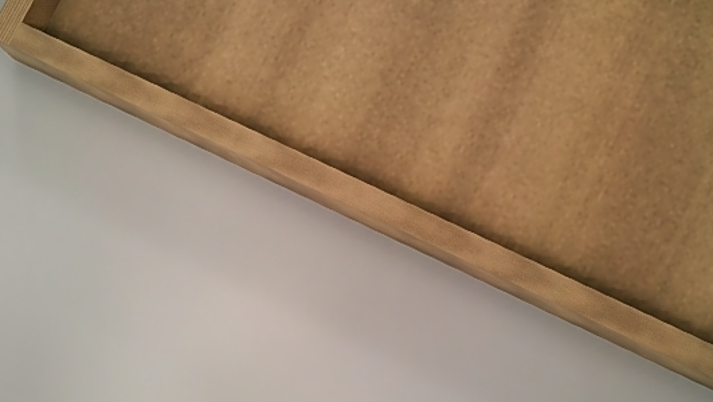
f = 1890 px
> I'd like to know the distance between the wooden tray wall at (501, 272) and the point at (708, 151). Tell me briefly.
Around 7.2 centimeters.
> What's the as-the-crow-flies distance from the point at (563, 149) to the point at (262, 229)? Tell me briefly.
I get 9.3 centimeters.
> Give me the depth of the wooden tray wall at (501, 272). Tell me briefly.
The camera is 52.9 centimeters from the wooden tray wall at (501, 272).
